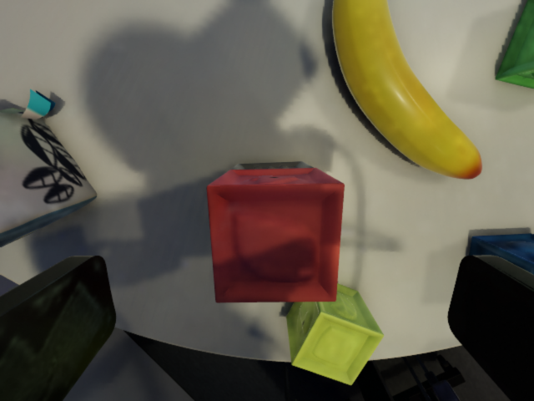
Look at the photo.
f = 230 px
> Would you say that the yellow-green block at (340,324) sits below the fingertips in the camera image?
Yes.
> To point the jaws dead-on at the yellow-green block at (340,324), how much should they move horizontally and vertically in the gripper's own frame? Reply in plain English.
Aligning the claw with the yellow-green block at (340,324) in the gripper frame takes 52 mm right and 99 mm down.
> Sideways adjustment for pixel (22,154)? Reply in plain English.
Measured left/right from the fingertips, pixel (22,154) sits 170 mm left.
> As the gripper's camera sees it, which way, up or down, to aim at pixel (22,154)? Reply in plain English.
Per the wrist feed, pointing the jaws at pixel (22,154) needs a move up.
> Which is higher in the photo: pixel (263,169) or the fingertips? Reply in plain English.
Pixel (263,169) is higher in the photo.
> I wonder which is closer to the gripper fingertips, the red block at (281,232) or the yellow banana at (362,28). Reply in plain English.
From the fingertips, the nearer of the red block at (281,232) and the yellow banana at (362,28) is the red block.
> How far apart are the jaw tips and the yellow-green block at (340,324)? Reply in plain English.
The Euclidean distance from the gripper fingertips to the yellow-green block at (340,324) is 138 mm.
